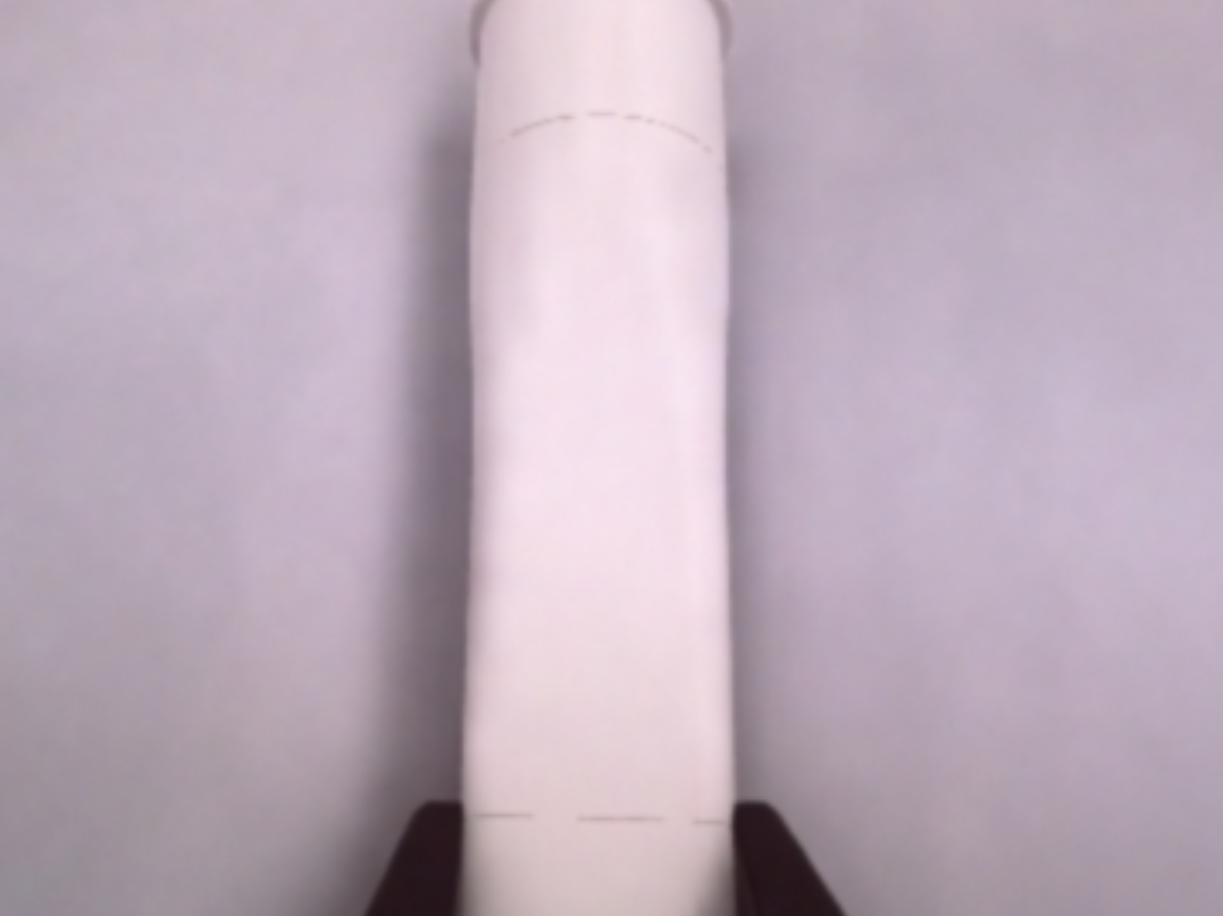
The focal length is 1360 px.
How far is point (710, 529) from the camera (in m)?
0.10
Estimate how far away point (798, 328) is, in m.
0.13
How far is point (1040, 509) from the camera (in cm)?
12.1
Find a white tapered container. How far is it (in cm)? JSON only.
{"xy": [648, 788], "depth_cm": 9.0}
